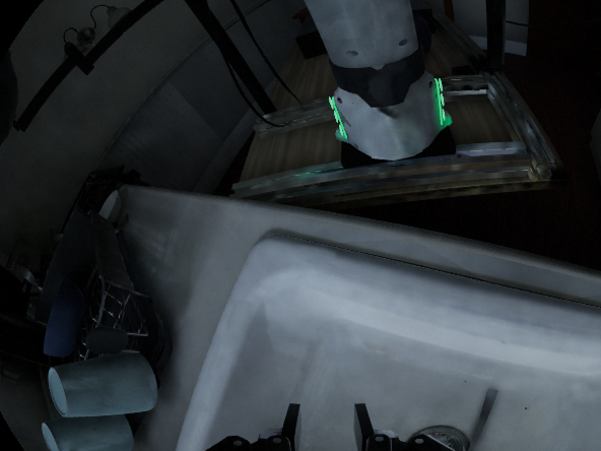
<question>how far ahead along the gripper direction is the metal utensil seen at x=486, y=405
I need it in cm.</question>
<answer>15.3 cm.</answer>
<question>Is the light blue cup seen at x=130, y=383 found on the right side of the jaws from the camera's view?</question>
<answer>Nope.</answer>
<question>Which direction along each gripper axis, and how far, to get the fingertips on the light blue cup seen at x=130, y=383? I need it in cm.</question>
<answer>Left 22.6 cm; down 4.7 cm; forward 6.9 cm.</answer>
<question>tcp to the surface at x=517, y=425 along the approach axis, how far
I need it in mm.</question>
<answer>123 mm.</answer>
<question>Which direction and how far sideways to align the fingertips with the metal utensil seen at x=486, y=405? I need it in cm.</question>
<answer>Right 24.6 cm.</answer>
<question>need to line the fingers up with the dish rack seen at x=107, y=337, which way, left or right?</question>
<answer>Left.</answer>
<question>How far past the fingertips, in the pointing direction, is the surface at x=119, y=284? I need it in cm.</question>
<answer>11.7 cm.</answer>
